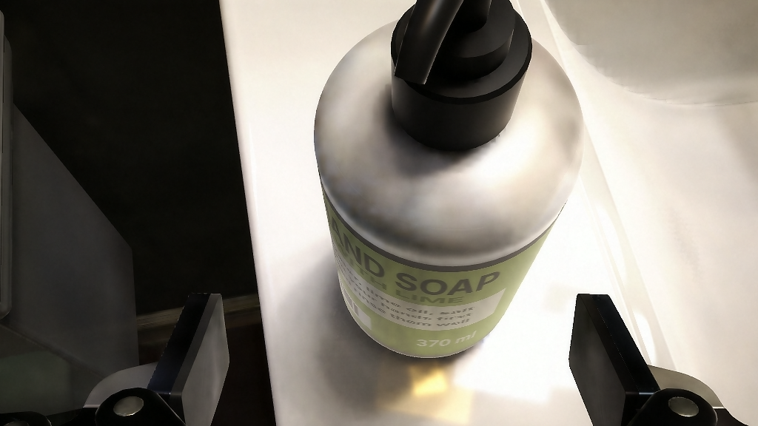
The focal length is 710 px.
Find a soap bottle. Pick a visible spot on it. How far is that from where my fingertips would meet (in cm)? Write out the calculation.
Where the fingertips would meet: at (397, 297), depth ≈ 18.7 cm
Soap bottle: at (407, 209), depth ≈ 15.8 cm
Forward = object depth - fingertip depth = 15.8 - 18.7 = -2.9 cm
Right of the fingertips ≈ 0.1 cm
Down from the fingertips ≈ -2.3 cm
Straight-line distance = sqrt(forward^2 + right^2 + down^2) = sqrt((-2.9)^2 + 0.1^2 + (-2.3)^2) = 3.7 cm
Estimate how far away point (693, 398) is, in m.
0.131
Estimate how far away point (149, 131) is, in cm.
65.9
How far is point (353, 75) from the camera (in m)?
0.170
